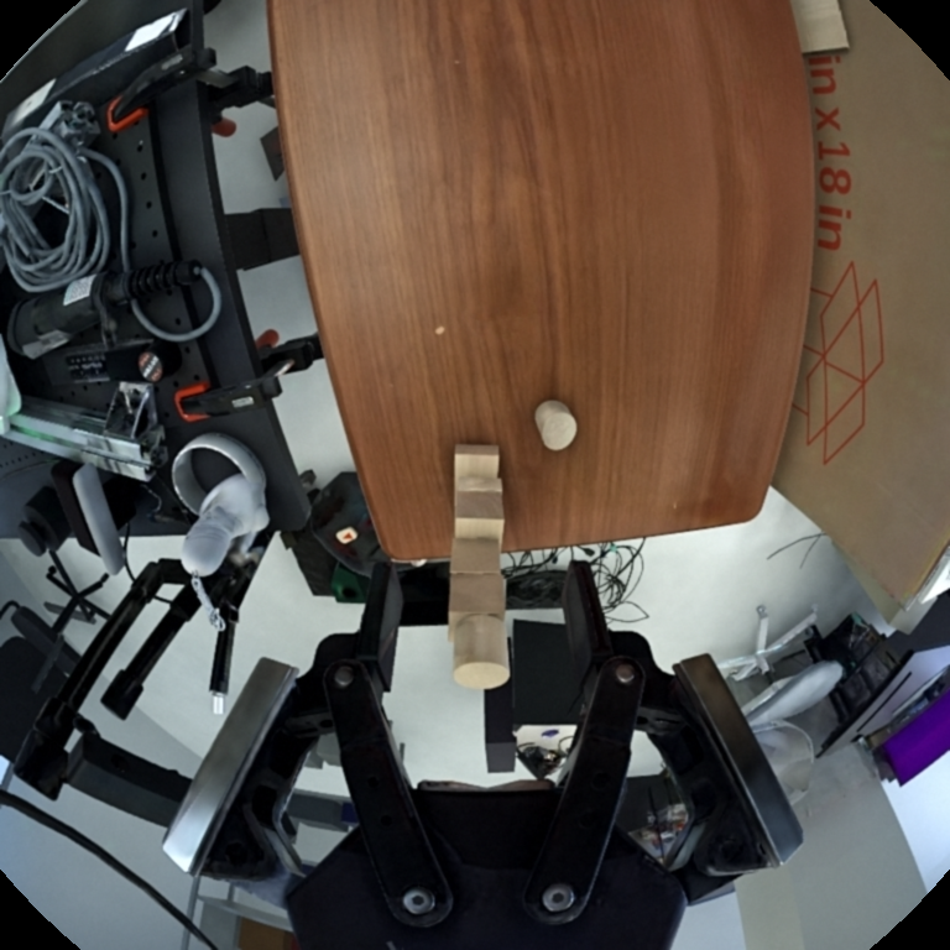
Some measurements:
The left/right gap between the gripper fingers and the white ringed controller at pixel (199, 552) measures 8.4 inches left.
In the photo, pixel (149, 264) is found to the left of the gripper.
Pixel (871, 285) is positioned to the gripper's right.
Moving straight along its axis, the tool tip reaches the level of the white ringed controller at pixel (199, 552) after 3.7 inches.
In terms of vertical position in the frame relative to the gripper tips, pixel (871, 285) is further up.
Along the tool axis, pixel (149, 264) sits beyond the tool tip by 7.6 inches.
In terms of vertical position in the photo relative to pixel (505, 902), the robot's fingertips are further up.
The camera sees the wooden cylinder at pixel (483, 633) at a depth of 8.1 inches.
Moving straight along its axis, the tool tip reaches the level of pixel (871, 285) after 4.9 inches.
